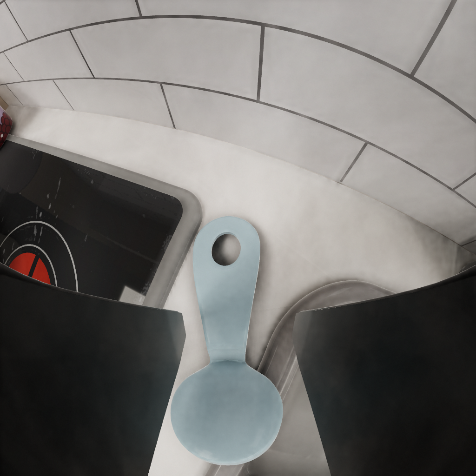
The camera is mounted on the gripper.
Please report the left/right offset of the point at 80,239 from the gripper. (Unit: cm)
Maybe 8.2cm left.

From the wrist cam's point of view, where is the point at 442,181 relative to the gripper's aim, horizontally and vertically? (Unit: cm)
Adjust 9.3cm right and 5.1cm up.

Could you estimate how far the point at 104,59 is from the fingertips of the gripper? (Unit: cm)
I'd put it at 13.9cm.

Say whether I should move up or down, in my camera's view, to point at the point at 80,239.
Head up to aim at the point at 80,239.

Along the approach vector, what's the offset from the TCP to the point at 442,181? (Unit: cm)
Something like 2.2cm.

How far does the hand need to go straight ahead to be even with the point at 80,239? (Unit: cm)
The point at 80,239: 3.7cm.

